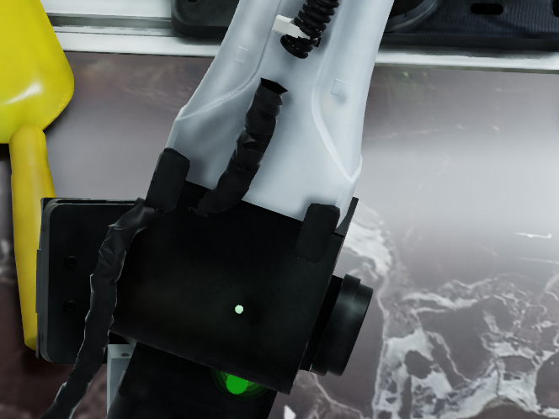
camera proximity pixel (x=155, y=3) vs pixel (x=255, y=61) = pixel (x=255, y=61)
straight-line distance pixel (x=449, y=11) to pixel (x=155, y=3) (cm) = 14.5
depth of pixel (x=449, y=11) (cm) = 117.0
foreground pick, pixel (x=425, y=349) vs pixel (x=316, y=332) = pixel (x=316, y=332)
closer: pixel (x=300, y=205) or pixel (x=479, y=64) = pixel (x=300, y=205)
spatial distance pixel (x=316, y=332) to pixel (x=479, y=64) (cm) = 35.6
